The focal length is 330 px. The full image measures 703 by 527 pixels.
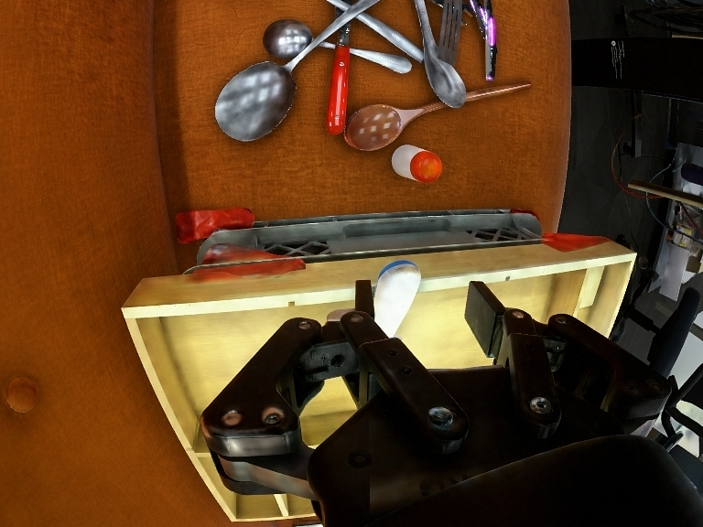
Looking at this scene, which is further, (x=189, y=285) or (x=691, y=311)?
(x=691, y=311)

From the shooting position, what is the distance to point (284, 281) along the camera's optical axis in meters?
0.206

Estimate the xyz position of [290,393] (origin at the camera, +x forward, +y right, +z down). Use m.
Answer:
(0.094, -0.018, 0.039)

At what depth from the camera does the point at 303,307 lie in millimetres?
235

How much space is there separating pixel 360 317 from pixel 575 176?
1.178 metres

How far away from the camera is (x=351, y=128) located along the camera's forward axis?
0.296 m

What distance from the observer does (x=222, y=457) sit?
2.65 inches

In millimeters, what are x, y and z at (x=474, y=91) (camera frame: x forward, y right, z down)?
(303, 130, -181)

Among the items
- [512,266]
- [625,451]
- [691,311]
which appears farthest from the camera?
[691,311]

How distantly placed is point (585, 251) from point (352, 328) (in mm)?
261

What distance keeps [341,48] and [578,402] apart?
30.6 centimetres

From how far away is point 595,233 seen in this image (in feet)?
3.583

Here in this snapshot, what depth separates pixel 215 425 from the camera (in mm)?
66

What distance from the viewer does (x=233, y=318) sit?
0.228 meters

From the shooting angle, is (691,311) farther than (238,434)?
Yes

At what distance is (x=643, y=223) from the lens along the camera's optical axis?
1.196m

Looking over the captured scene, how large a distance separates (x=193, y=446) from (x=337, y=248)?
0.719 ft
